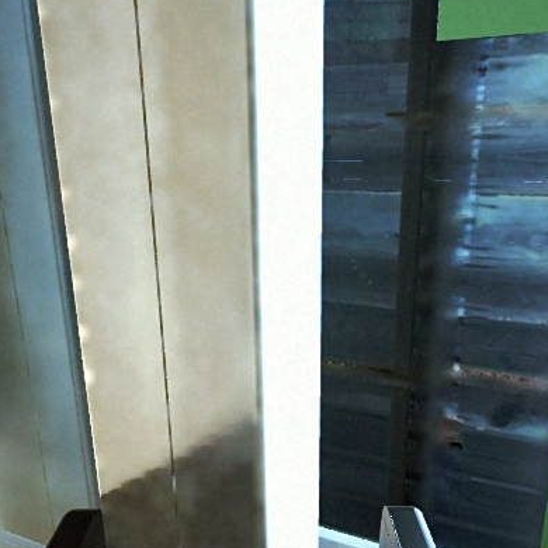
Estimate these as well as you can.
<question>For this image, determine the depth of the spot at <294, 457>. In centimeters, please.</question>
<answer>~8.4 cm</answer>
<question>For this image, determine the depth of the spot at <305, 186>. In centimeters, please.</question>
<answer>~7.7 cm</answer>
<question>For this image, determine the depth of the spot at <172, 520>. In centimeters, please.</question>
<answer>~7.9 cm</answer>
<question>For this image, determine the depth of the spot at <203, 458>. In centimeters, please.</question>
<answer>~7.3 cm</answer>
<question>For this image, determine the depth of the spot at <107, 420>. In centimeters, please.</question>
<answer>~7.8 cm</answer>
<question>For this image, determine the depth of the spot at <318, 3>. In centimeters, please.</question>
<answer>~7.5 cm</answer>
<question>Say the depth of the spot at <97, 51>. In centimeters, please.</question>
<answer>~6.0 cm</answer>
